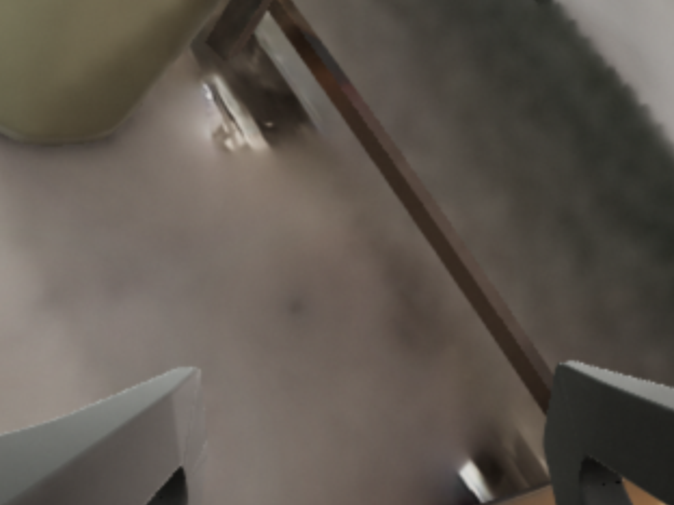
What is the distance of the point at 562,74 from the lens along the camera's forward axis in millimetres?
1504

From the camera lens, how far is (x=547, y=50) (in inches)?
60.18

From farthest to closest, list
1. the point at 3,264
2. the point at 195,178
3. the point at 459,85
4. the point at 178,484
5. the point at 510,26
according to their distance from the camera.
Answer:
1. the point at 510,26
2. the point at 459,85
3. the point at 195,178
4. the point at 3,264
5. the point at 178,484

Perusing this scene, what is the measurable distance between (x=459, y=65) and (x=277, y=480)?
0.884 m

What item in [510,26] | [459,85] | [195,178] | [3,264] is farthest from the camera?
[510,26]

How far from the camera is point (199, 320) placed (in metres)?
0.723

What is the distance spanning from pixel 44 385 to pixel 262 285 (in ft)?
0.921

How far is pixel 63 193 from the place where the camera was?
70.5cm

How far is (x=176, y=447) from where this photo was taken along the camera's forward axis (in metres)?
0.074

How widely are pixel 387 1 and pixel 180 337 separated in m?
0.839

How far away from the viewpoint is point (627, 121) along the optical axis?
1.572m

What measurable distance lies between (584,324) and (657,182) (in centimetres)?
61.8

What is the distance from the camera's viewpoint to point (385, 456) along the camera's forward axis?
0.758 metres

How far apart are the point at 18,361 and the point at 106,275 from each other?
138mm

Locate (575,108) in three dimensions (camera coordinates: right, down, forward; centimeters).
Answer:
(53.5, -31.1, 144.6)

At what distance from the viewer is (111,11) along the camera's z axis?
1.717 ft

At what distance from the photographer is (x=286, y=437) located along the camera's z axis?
708mm

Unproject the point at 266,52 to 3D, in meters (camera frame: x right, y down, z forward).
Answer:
(-0.105, -0.298, 0.993)

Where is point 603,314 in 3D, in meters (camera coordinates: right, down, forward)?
(0.453, 0.113, 1.112)

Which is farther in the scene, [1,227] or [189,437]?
[1,227]

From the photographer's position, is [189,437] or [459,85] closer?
[189,437]

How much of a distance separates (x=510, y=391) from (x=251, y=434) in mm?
391

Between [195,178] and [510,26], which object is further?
[510,26]
